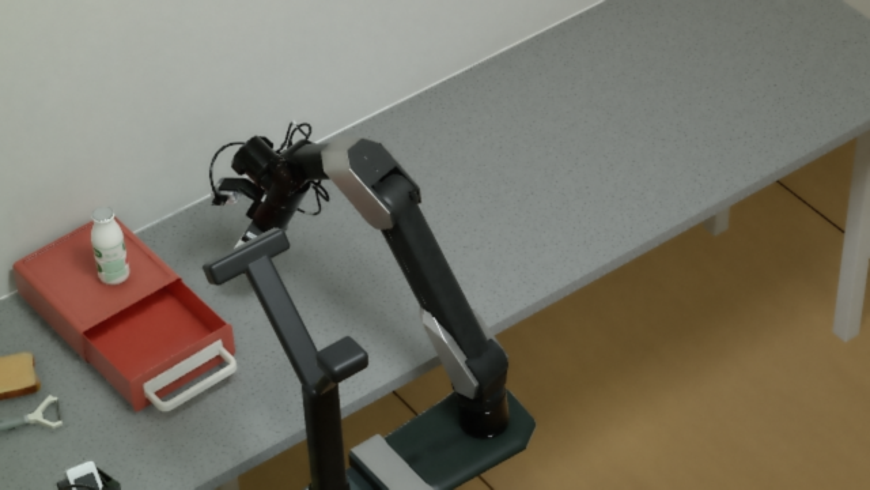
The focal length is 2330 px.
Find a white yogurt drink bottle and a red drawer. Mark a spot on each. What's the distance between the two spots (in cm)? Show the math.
White yogurt drink bottle: pixel (112, 266), depth ~ 375.8 cm
Red drawer: pixel (112, 330), depth ~ 381.3 cm
Gap across the image ~ 10.5 cm
Depth gap = 381.3 - 375.8 = 5.5 cm
Straight-line distance = sqrt(gap across the image**2 + depth gap**2) = sqrt(10.5**2 + 5.5**2) = 11.9 cm
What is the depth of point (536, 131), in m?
4.152
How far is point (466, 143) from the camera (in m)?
4.134
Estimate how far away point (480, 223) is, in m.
3.983
